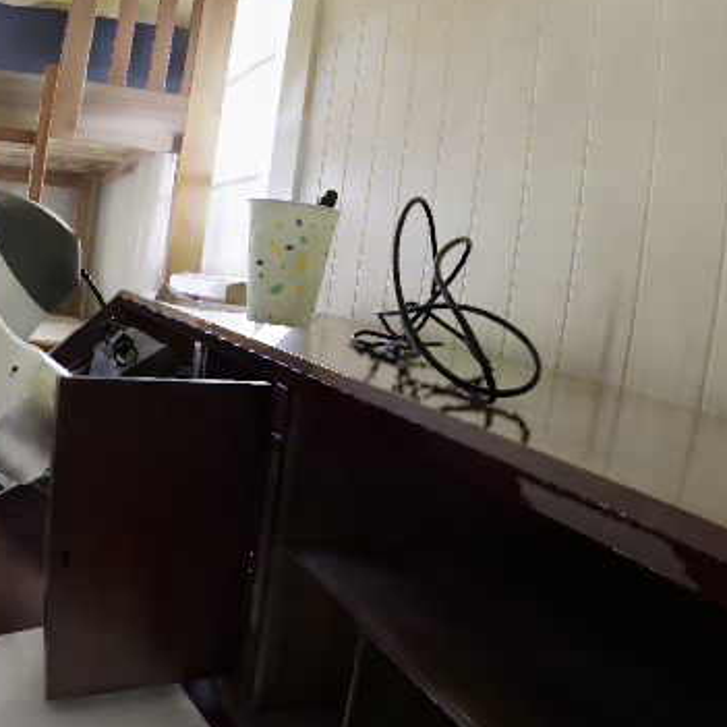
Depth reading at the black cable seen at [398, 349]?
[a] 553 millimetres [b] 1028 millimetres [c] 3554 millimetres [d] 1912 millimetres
[a]

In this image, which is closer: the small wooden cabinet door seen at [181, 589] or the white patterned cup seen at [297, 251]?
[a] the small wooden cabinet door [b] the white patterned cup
[a]

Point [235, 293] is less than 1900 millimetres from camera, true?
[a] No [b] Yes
[b]

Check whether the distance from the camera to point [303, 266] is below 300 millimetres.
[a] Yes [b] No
[b]

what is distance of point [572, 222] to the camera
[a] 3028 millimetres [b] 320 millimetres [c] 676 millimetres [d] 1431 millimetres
[c]

